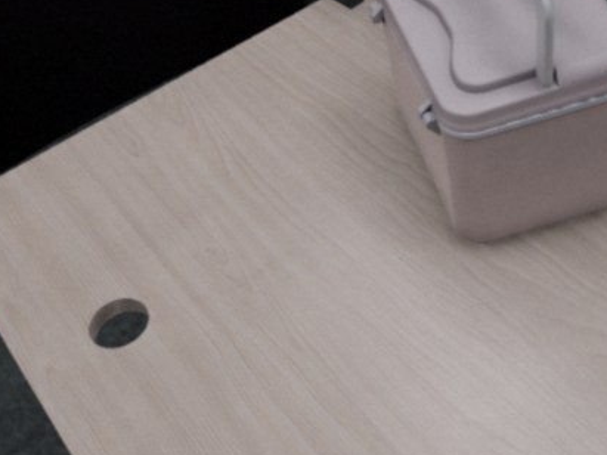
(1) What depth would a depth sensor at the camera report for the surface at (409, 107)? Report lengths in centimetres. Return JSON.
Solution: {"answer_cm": 87.1}
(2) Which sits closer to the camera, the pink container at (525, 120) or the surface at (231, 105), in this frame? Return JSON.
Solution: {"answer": "pink container at (525, 120)"}
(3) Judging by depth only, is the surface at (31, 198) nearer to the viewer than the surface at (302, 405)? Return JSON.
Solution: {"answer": false}
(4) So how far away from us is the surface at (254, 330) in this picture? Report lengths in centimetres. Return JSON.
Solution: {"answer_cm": 80.0}
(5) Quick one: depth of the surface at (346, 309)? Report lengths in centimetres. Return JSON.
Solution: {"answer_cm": 79.7}
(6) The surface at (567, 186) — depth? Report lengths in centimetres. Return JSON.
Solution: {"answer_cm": 78.6}
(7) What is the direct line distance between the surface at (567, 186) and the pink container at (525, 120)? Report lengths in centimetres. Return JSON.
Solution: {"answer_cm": 9.3}
